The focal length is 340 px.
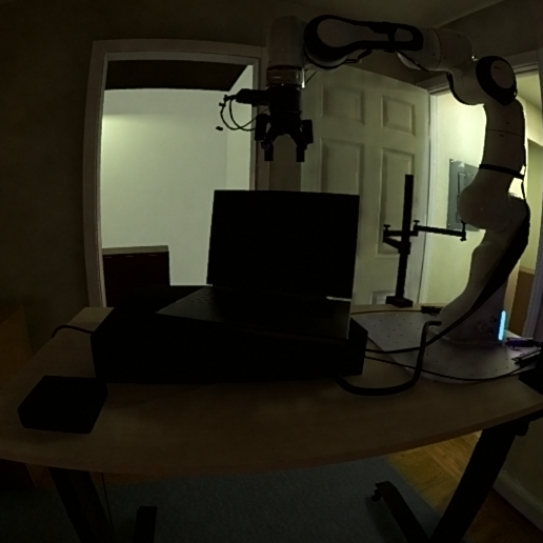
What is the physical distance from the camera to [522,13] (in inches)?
38.45

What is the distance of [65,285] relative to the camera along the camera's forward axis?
1445mm

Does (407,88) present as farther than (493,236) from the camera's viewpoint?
Yes

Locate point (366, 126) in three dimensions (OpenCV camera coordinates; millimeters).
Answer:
(496, -756, 1634)

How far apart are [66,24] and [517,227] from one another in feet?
6.60

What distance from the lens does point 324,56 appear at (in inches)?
22.62

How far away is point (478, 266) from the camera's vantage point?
749mm

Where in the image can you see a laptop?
(292,228)

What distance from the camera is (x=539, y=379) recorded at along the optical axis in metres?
0.51

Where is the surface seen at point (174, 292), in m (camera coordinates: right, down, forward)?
(-0.232, 0.048, 0.793)

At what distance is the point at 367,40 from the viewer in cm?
55.5

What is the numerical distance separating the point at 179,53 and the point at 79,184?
0.80 m

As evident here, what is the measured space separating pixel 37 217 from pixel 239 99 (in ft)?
3.96

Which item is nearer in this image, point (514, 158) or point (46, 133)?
point (514, 158)

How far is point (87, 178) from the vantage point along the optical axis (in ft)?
4.53

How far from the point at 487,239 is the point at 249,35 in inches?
58.54

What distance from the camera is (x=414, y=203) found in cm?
181.3

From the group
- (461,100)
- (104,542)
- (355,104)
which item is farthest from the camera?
(355,104)
